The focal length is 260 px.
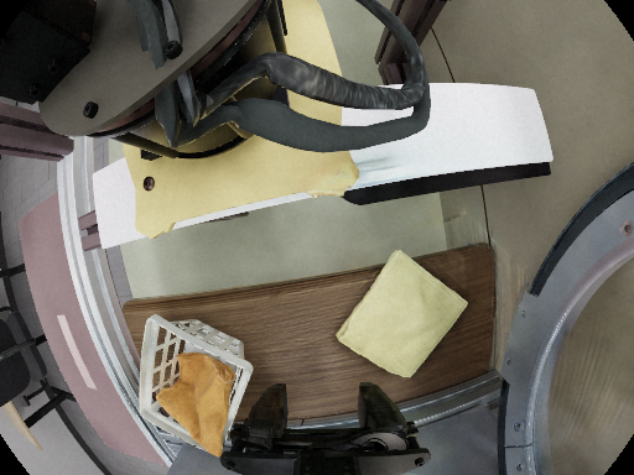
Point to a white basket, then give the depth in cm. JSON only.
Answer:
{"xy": [193, 338], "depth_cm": 18.3}

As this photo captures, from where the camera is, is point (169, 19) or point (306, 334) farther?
point (306, 334)

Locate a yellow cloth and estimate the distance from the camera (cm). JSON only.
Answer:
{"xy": [410, 302], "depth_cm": 22.9}

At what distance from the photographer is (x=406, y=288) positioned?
0.227 metres

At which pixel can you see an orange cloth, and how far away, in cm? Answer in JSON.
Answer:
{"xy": [192, 396], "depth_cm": 22.8}

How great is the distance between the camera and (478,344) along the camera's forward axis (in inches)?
9.40

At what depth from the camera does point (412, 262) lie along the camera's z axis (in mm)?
224

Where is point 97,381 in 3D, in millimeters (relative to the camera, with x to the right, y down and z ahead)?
(-566, 371, 413)

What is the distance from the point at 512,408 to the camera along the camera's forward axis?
4.60 inches

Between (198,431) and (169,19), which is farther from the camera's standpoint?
(198,431)

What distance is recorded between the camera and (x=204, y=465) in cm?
18.5

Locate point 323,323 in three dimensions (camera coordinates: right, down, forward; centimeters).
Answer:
(0.7, 8.3, 23.9)

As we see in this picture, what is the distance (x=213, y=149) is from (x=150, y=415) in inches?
11.66

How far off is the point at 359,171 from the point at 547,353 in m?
0.166

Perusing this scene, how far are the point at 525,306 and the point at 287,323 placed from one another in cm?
20.7

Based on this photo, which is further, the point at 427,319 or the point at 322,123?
the point at 427,319

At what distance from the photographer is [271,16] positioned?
0.071m

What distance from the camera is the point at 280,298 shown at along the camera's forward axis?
9.35 inches

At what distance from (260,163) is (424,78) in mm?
89

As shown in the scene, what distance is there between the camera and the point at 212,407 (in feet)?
0.655
